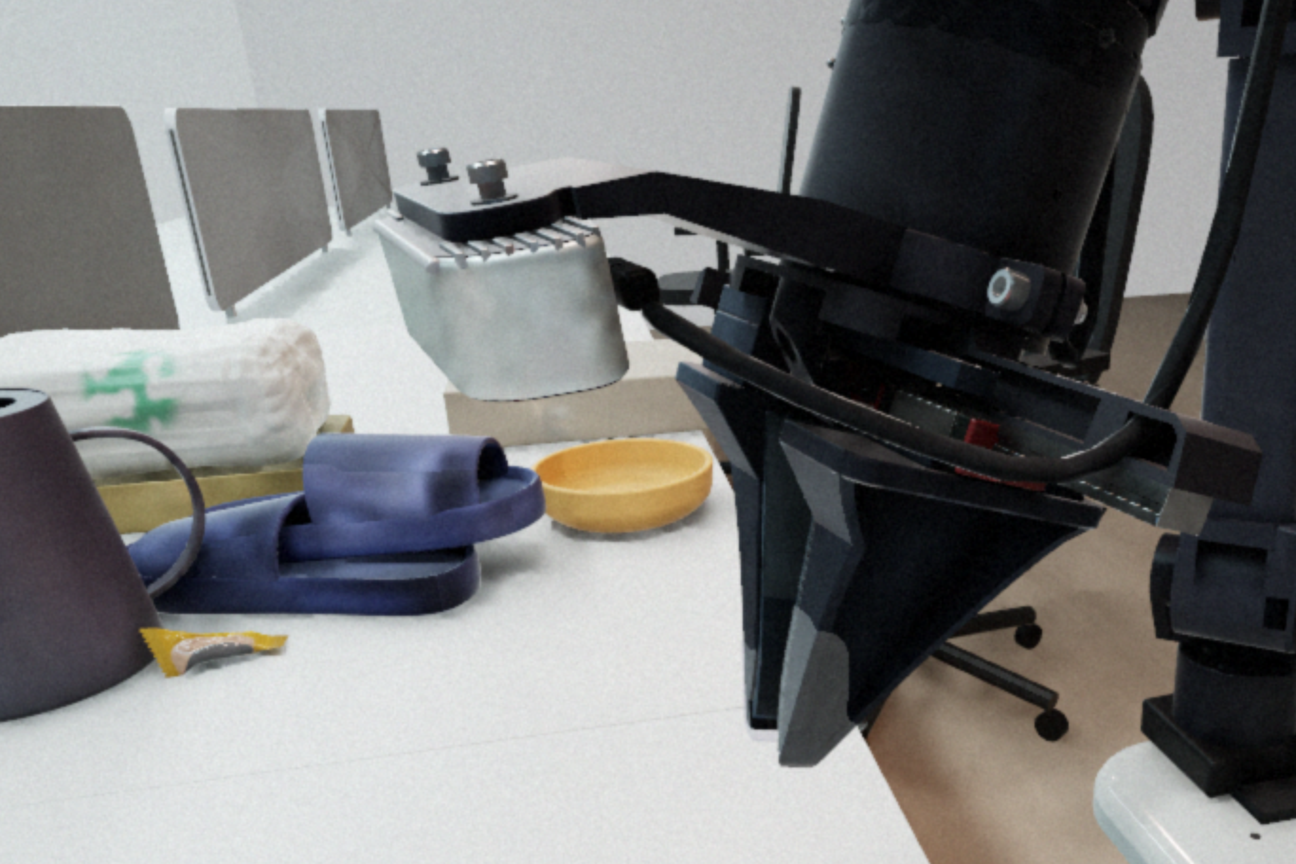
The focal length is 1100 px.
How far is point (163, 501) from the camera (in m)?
0.93
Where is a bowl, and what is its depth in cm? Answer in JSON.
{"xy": [662, 480], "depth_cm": 99.7}
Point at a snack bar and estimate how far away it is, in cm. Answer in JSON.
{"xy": [186, 650], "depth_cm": 69.3}
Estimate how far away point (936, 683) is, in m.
2.19
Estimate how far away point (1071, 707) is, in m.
2.09
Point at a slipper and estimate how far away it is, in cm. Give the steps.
Position in the image: (431, 478)
Endpoints: (368, 434), (379, 554)
Apparent size = sqrt((379 - 368)^2 + (554 - 434)^2) = 121 px
Actual size ≈ 9.0 cm
Depth = focal length * actual size / apparent size = 1100 * 9.0 / 121 = 81.8 cm
